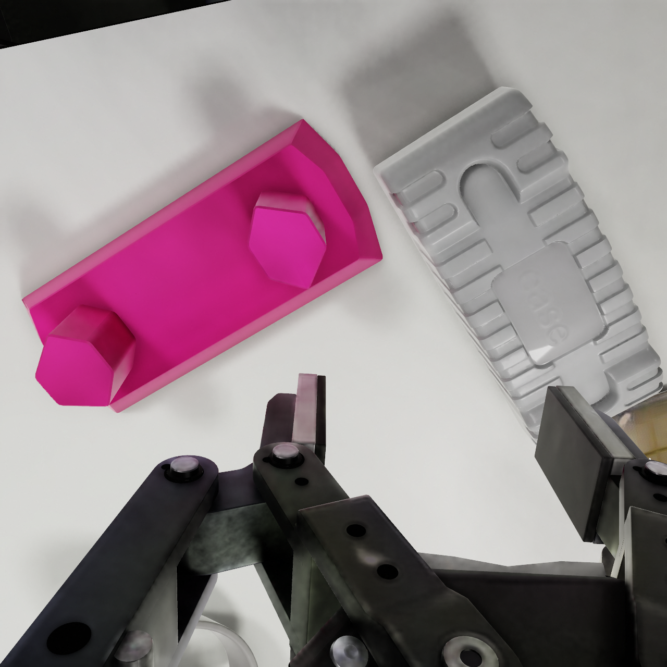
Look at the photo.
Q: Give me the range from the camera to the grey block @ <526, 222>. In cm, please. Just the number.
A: 21.2
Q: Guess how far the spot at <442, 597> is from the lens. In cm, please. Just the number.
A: 8.0
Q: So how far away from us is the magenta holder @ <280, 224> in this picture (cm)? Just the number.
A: 20.9
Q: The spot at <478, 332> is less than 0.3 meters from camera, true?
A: Yes.
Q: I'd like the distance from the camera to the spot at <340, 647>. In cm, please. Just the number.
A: 7.8
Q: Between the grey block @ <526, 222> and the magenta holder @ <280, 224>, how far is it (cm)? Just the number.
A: 8.5
